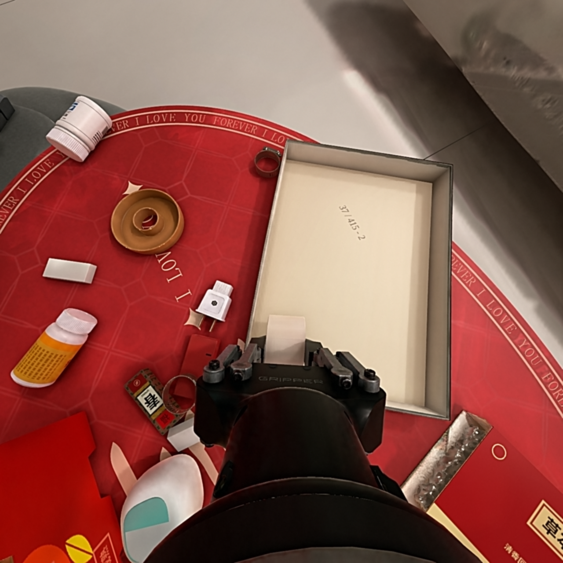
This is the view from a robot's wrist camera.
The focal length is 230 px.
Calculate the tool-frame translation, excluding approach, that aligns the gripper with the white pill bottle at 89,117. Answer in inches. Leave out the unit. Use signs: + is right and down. [-9.7, -10.4]
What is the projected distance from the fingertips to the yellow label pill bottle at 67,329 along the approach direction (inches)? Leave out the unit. 0.3
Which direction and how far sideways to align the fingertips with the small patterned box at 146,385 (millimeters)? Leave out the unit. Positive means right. -147
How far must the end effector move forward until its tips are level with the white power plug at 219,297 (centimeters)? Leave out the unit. 3.2
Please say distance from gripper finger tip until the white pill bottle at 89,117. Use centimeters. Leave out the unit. 37.0
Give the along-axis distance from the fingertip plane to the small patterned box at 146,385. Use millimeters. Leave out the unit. 13
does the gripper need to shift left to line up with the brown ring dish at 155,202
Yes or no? yes
